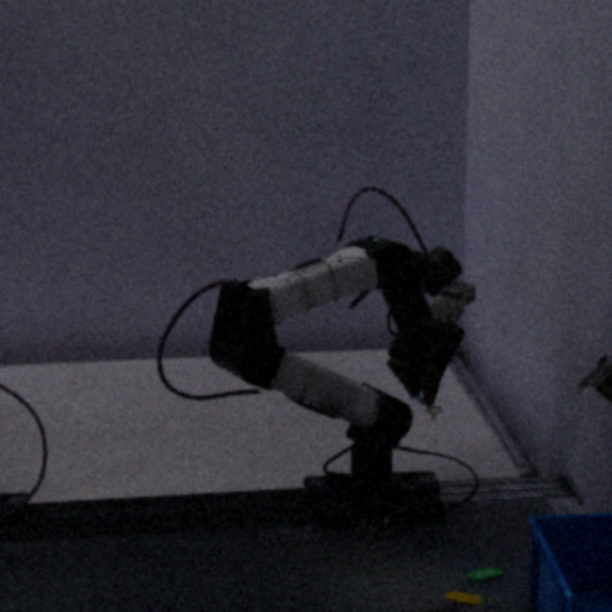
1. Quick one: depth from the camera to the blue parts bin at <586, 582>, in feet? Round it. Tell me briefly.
About 5 feet.
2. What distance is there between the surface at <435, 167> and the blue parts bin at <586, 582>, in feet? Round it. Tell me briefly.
My estimate is 4 feet.
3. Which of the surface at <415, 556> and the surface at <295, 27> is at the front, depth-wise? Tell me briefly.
Should be the surface at <415, 556>.
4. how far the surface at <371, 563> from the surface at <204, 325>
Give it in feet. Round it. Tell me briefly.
Looks like 3 feet.
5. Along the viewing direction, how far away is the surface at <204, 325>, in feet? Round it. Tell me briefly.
That's 9 feet.
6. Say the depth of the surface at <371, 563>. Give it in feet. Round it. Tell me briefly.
It's 5 feet away.
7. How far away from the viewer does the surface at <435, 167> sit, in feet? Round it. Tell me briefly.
It's 8 feet away.
